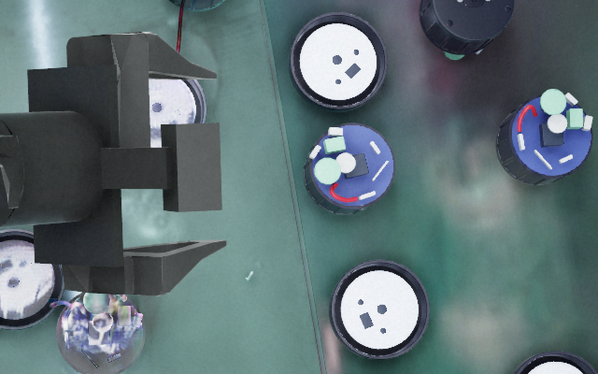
Point <58, 27> — depth (cm)? No need to be exact. Don't use digits.
One hundred thirty-one centimetres
Point <249, 21> — depth (cm)? No need to be exact. Don't use digits.
One hundred thirty-two centimetres
Point <323, 126> — depth (cm)? No need to be exact. Don't use digits.
One hundred thirty-two centimetres
Point <560, 110> — depth (cm)? No need to be exact. Don't use digits.
One hundred twenty-seven centimetres
Point <594, 280> — depth (cm)? No need to be exact. Don't use digits.
One hundred thirty-three centimetres
Point <132, 301> — depth (cm)? No need to be exact. Don't use digits.
One hundred twenty-four centimetres
Compute the depth of point <114, 216> in camera coordinates. In cm, please. No need to be exact. Don't use digits.
Ninety-seven centimetres
Find the real distance, not the image one, between point <560, 110> and point <58, 27>. In cm, please. No need to be exact. Don't use digits.
Thirty-four centimetres
